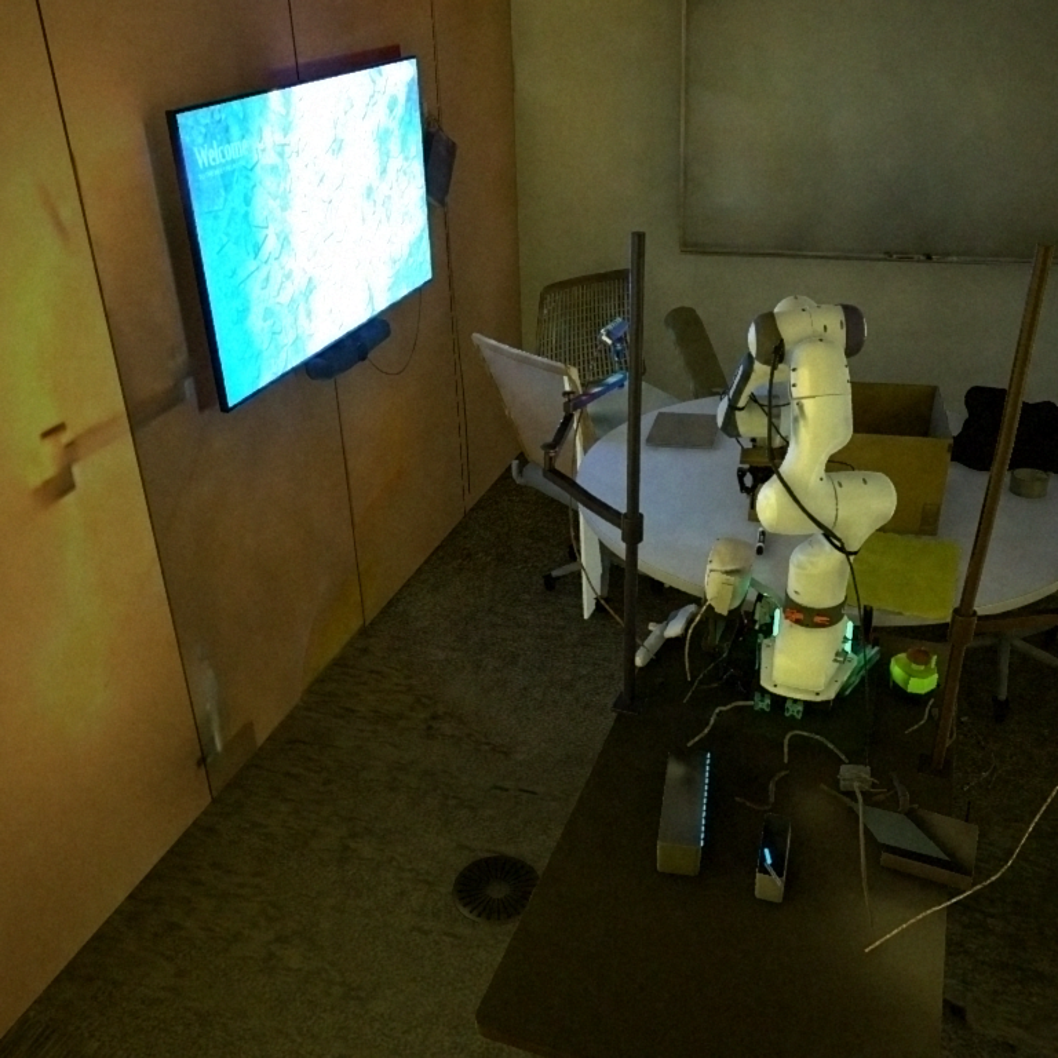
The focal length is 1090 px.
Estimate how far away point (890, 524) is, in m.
2.72
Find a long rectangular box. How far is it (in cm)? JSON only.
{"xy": [688, 817], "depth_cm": 175.1}
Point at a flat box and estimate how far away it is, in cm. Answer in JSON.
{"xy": [911, 853], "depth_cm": 171.2}
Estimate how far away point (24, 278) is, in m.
2.12
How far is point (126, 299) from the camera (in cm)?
240.0
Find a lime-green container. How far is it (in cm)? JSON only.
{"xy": [919, 688], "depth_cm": 206.6}
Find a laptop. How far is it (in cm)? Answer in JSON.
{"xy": [701, 431], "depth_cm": 328.7}
